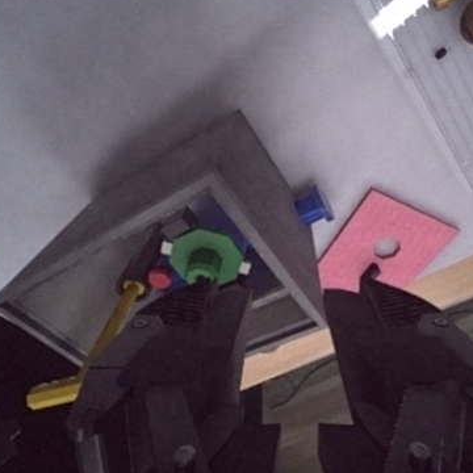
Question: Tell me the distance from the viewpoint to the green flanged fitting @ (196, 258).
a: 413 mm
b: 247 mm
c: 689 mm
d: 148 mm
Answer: b

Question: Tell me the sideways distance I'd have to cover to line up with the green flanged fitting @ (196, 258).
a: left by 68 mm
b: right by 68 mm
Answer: a

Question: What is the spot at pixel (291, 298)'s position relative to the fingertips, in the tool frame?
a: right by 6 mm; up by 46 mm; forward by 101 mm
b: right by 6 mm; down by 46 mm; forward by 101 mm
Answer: b

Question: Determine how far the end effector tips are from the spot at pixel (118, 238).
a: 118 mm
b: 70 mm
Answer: a

